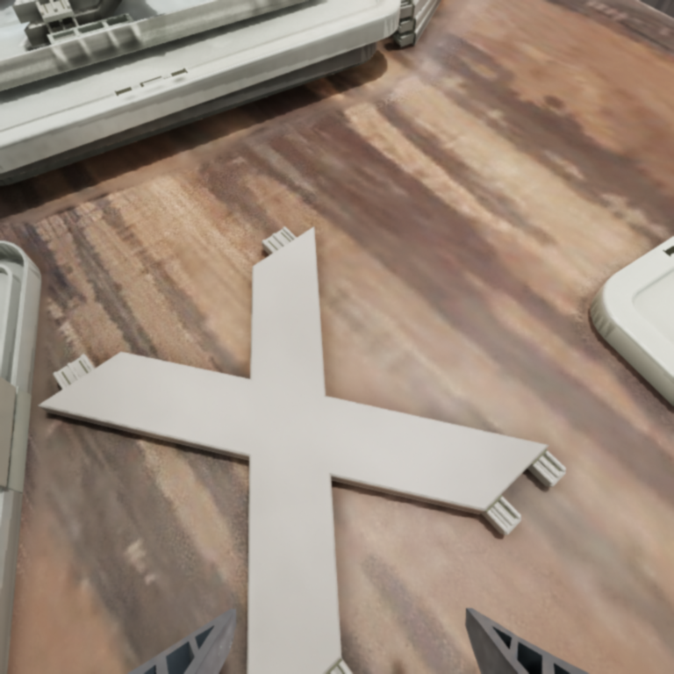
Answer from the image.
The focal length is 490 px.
Q: Tell me which of the point at (46, 50) and the point at (178, 649) sits nearer to the lens. Use a full sentence.
A: Between the point at (46, 50) and the point at (178, 649), the one that comes first in depth is the point at (178, 649).
Q: Tell me which of the point at (17, 91) and the point at (126, 397) sits nearer to the lens. Use a full sentence.
A: Between the point at (17, 91) and the point at (126, 397), the one that comes first in depth is the point at (126, 397).
Q: Tell me which of the point at (144, 54) and the point at (225, 641) sits nearer to the lens. Use a full sentence.
A: Between the point at (144, 54) and the point at (225, 641), the one that comes first in depth is the point at (225, 641).
Q: How far does the point at (340, 57) lie from the point of view of this shot? Use a full sentence.
A: The distance between the lens and the point at (340, 57) is 11.8 inches.
Q: Not the pixel distance, the real one: how far is the point at (126, 397) from the point at (225, 641)? Use a full sentence.
A: Measured point to point, the point at (126, 397) and the point at (225, 641) are 4.8 inches apart.
